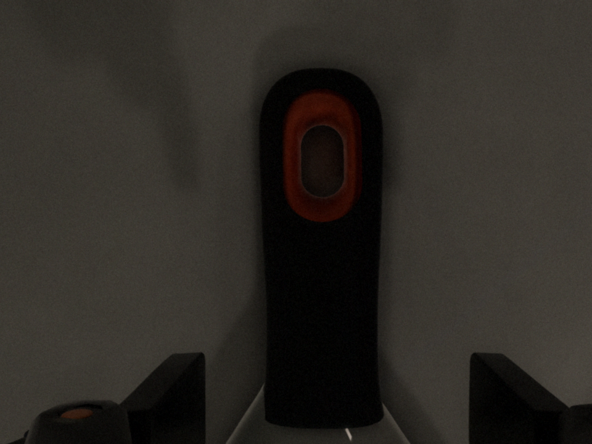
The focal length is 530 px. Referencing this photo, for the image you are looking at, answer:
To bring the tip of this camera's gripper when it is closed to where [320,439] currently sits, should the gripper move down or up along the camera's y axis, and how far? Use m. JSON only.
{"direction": "down", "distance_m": 0.021}

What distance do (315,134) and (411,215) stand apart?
0.042 meters

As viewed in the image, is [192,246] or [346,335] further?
[192,246]

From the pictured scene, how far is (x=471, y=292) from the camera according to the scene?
177mm

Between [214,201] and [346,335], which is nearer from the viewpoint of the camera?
[346,335]

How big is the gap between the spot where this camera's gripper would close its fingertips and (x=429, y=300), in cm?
6.8

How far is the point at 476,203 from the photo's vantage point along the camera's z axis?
177mm

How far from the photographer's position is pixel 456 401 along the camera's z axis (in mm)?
177

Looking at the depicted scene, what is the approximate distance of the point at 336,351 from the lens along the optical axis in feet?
0.476

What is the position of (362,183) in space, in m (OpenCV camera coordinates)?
(0.019, -0.011, 0.150)

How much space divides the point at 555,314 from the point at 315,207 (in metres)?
0.093

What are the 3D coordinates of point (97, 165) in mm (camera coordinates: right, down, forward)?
(-66, -19, 183)

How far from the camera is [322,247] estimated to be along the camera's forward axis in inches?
5.78

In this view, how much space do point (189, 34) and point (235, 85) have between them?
23 mm

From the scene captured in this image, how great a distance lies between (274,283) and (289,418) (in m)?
0.036

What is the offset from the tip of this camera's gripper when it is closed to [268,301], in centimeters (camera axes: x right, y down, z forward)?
(-1.7, -1.6, 3.1)

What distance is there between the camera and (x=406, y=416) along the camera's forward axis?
0.584 feet

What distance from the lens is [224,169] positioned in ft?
0.592

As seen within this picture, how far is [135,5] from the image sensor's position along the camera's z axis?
0.596ft

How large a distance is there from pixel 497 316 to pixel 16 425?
0.544ft

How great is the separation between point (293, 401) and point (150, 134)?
0.099 metres

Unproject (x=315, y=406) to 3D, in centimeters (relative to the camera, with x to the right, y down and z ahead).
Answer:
(0.5, 5.0, 14.3)

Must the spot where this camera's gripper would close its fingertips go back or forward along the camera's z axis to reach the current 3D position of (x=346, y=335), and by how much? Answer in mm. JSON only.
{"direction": "forward", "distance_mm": 24}

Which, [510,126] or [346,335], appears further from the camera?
[510,126]

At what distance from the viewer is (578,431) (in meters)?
0.067
